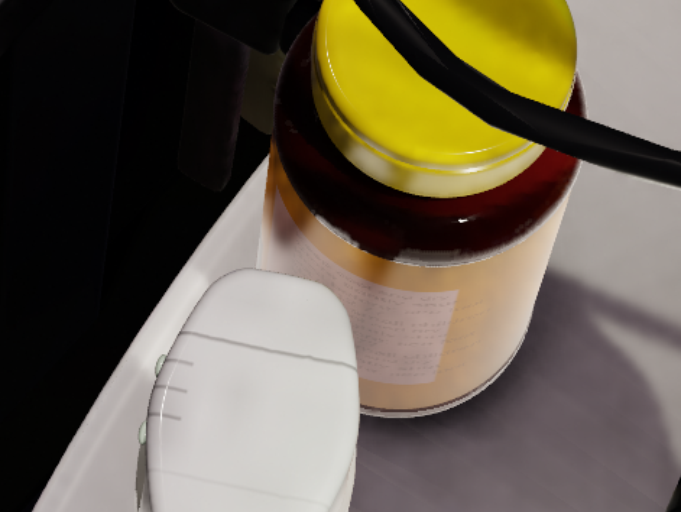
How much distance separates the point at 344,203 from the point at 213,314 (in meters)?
0.053

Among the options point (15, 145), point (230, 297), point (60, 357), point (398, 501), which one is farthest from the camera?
point (60, 357)

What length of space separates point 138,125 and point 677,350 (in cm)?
119.4

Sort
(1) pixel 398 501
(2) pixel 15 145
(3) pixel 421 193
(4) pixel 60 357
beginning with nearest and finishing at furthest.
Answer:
(3) pixel 421 193 < (1) pixel 398 501 < (2) pixel 15 145 < (4) pixel 60 357

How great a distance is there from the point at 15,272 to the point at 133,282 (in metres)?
0.188

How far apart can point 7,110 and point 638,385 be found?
669mm

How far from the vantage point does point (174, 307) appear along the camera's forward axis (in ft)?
2.090

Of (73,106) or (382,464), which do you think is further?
(73,106)

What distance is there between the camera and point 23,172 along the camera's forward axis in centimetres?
134.9

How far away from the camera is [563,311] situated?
0.641m

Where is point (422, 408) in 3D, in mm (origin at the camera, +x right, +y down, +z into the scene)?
(14, 27, 624)

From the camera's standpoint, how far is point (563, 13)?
0.543m

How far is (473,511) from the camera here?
626mm

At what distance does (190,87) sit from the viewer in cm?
94.5

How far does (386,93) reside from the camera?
536 mm

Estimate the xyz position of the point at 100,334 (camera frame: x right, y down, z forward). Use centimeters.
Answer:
(-10.8, 3.6, 160.8)

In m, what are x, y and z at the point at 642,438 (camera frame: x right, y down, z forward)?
(0.054, 0.032, 0.633)

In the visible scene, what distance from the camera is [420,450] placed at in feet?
2.066

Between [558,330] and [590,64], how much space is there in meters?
0.053

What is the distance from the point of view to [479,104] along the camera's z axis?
0.460 meters

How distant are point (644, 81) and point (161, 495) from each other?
19.2cm

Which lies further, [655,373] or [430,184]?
[655,373]

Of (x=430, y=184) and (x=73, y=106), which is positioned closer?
(x=430, y=184)
